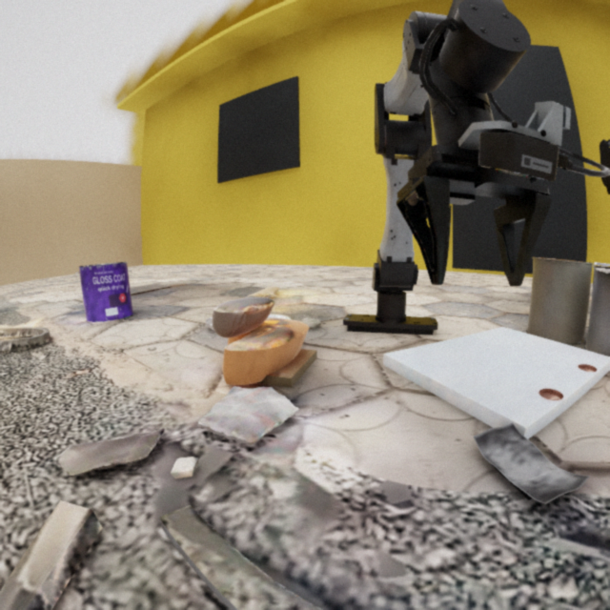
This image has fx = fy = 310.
<question>Let me know how far beyond the flat grey scrap at <88, 462> the grey can at <555, 312> sits along the viewing direction.</question>
<answer>It's 27.6 centimeters farther away.</answer>
<question>is the white panel at <517, 379> more distant from the lens than the long narrow strip at <71, 528></question>
<answer>yes</answer>
<question>Say whether the dark grey curved sheet at <498, 449> sits closer to the lens than the point at <241, 376> does.</question>
<answer>yes</answer>
